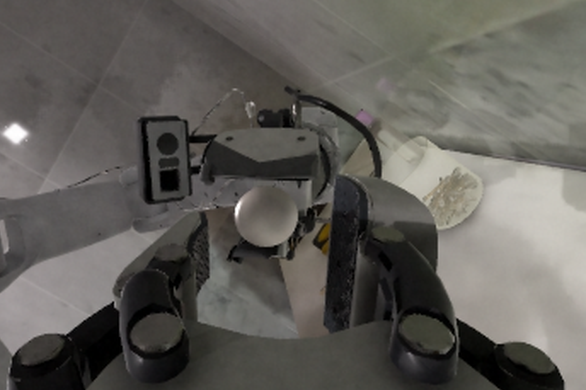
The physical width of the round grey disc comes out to 0.03 metres.
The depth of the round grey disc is 0.17 metres.
